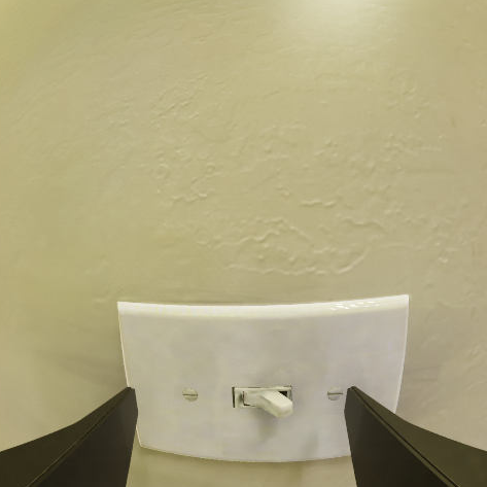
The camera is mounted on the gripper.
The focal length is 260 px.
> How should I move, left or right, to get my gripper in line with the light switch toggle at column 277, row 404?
right
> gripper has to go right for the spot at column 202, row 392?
no
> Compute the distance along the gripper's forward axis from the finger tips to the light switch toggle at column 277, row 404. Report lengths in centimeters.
0.8 centimeters
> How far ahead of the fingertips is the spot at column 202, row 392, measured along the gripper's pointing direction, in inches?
0.9 inches
